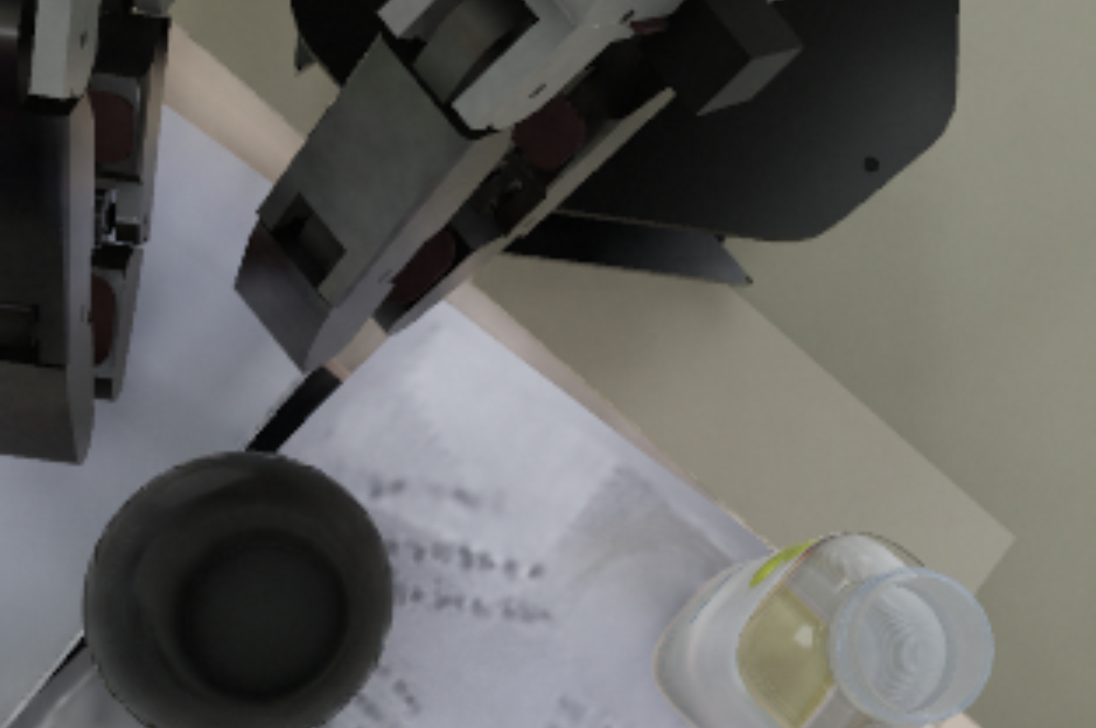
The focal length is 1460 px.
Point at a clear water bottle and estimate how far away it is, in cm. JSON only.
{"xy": [730, 645], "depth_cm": 43.2}
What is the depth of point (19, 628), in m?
0.493
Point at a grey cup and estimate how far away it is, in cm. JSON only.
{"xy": [267, 558], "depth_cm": 51.2}
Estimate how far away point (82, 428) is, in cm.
44.1
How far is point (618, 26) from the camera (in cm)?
35.7
